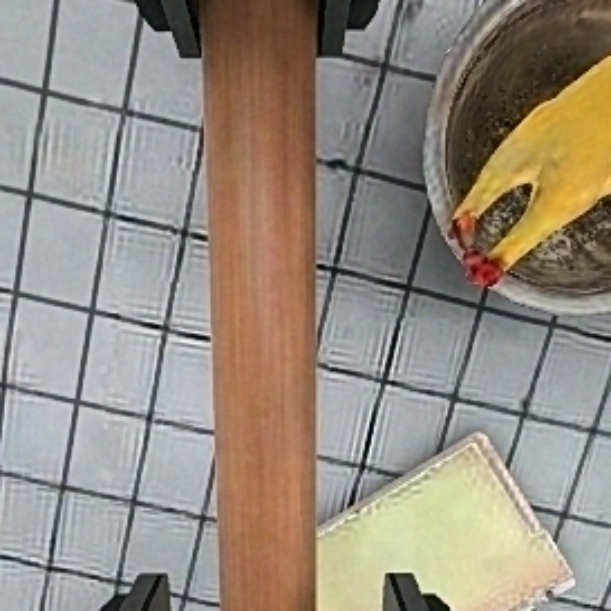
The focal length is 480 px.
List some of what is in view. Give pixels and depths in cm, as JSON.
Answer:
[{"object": "yellow rubber chicken", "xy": [598, 117], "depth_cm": 18.3}]

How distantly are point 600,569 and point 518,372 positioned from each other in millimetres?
121

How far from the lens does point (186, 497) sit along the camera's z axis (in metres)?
0.24

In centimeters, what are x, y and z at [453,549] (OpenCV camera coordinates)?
(7.7, 13.1, 22.8)

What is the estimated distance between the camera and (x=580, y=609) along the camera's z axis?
0.24m

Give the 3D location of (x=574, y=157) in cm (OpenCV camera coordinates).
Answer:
(9.1, -4.4, 18.6)

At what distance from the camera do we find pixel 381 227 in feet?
0.84

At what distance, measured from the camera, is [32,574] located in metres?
0.23

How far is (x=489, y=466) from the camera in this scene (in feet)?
0.76

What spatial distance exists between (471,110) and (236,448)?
19.5 cm

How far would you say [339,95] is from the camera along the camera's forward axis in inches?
10.25

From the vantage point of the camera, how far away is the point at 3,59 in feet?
0.84

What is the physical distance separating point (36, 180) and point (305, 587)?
23.2 centimetres

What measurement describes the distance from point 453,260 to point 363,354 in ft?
0.21

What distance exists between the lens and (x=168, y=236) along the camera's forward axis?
0.824 feet
